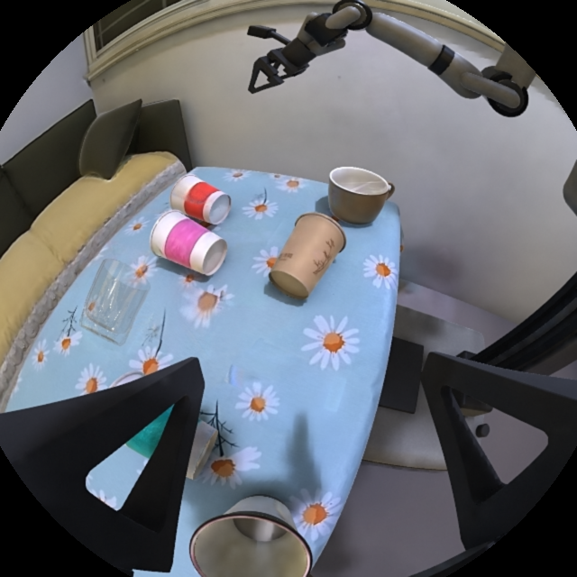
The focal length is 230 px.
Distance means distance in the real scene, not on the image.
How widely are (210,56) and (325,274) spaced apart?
2.769ft

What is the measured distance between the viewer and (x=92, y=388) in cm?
19.2

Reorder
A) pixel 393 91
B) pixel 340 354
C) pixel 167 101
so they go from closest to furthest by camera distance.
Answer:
pixel 340 354, pixel 393 91, pixel 167 101

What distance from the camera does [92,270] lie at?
0.305m

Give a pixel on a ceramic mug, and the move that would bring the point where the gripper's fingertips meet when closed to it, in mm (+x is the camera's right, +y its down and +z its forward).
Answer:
(357, 206), offset (95, -158, 244)

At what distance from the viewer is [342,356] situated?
0.235 meters

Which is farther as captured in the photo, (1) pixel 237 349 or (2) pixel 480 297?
(2) pixel 480 297

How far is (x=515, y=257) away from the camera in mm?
576

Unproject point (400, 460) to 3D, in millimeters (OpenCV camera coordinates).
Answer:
(271, 415, 389)

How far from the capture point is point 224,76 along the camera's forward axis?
505mm

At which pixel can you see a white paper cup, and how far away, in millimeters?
[214, 210], 339 millimeters

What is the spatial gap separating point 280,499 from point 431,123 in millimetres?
837

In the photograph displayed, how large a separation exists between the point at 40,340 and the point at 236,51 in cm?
91.2

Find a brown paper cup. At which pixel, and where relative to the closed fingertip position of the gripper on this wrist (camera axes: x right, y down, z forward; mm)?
[302,272], offset (3, -48, 160)

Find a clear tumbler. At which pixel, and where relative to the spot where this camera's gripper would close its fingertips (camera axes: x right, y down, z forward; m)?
(122, 287), offset (-0.203, -0.033, 0.134)

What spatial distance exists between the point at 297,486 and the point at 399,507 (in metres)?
0.667

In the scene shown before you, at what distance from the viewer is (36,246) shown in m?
0.394

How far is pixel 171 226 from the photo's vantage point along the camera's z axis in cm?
26.3

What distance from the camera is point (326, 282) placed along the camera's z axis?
29.4 cm

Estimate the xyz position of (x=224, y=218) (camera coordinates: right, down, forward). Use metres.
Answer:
(-0.111, -0.122, 0.371)

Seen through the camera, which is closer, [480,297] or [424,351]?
[424,351]
